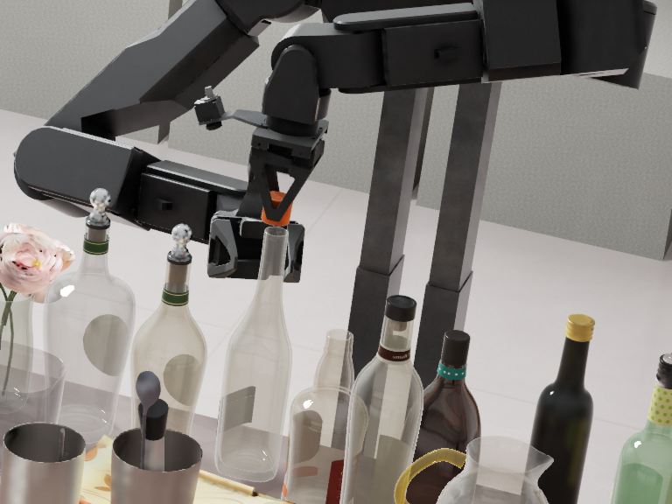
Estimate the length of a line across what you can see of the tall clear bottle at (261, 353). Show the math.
Actual size ~ 7.4 cm
Endpoints: (226, 349), (292, 357)
Size in pixels = sqrt((292 - 226)**2 + (357 - 349)**2) = 66 px
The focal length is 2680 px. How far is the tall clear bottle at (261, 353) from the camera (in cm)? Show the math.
Depth = focal length * actual size / size in pixels = 2680 * 7.4 / 66 = 300.5 cm
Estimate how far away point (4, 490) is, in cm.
273.5
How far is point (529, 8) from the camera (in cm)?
278.4
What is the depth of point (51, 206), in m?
3.323
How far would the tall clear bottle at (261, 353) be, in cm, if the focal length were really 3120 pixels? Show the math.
Depth = focal length * actual size / size in pixels = 3120 * 7.4 / 66 = 349.8 cm
